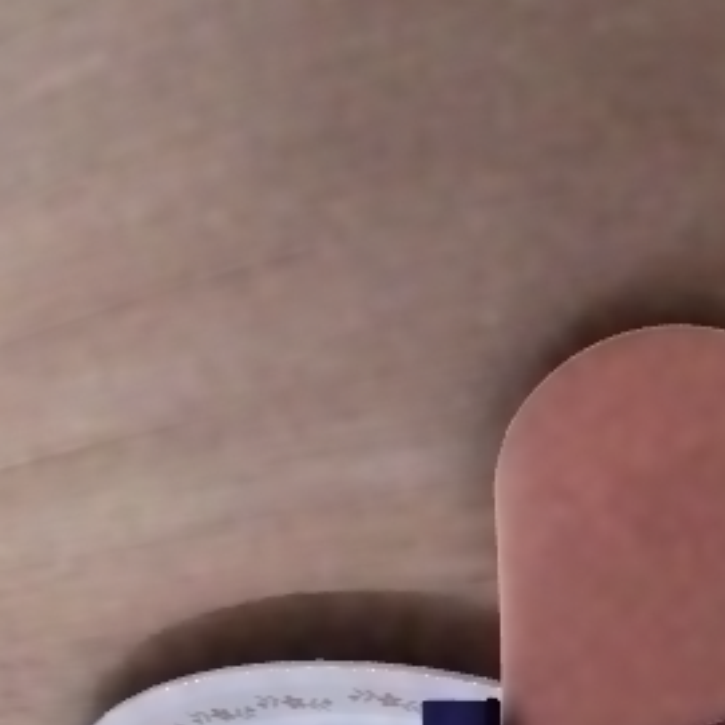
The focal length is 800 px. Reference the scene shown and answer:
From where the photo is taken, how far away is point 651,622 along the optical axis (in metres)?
0.092

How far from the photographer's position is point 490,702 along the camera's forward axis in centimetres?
11.2

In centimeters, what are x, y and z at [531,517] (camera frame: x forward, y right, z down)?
(13.5, 2.9, 2.7)

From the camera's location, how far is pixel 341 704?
22.3 cm

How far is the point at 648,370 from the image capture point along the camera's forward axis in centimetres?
14.3

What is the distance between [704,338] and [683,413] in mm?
29

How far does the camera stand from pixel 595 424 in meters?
0.138

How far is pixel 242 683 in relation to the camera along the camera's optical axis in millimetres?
218

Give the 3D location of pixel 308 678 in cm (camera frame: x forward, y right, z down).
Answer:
(21.3, -1.7, 8.7)

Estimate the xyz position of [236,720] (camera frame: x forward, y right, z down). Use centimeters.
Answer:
(23.5, -4.3, 11.1)

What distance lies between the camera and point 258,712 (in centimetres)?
23.0

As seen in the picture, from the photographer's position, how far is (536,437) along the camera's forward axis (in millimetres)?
152

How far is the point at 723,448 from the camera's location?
0.381 feet
